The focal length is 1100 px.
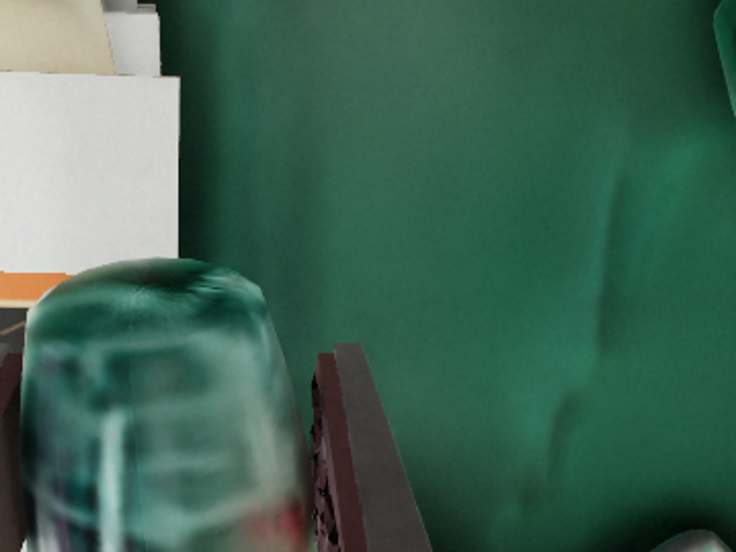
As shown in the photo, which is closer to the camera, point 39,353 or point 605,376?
point 39,353

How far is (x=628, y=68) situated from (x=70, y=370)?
0.124 meters

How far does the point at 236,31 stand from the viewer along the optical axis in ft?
0.618

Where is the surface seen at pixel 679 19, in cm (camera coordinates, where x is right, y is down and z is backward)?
(5.3, -4.4, -19.2)

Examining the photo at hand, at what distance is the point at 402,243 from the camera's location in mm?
217

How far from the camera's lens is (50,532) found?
0.122 m

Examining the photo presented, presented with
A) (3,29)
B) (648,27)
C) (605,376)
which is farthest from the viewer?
(605,376)

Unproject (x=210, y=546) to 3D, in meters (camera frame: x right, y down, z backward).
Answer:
(-0.017, 0.029, -0.121)

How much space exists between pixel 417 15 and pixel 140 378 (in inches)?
3.97

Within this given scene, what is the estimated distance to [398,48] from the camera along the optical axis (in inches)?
7.57

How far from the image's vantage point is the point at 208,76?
0.193 meters

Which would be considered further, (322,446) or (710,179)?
(710,179)

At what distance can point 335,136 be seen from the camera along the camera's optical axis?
20.2 cm

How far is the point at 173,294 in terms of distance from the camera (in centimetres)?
11.6

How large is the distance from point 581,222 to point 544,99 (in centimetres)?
2.9

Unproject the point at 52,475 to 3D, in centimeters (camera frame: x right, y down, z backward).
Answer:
(-3.4, 2.2, -11.8)

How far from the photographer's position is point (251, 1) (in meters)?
0.185

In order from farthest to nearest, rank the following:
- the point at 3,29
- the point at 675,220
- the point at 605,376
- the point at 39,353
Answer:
1. the point at 605,376
2. the point at 675,220
3. the point at 3,29
4. the point at 39,353

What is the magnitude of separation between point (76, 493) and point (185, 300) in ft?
0.079

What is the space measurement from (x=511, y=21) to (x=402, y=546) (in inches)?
4.67

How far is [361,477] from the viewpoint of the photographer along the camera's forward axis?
0.105 metres

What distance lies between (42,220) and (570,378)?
116 mm

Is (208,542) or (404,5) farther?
(404,5)
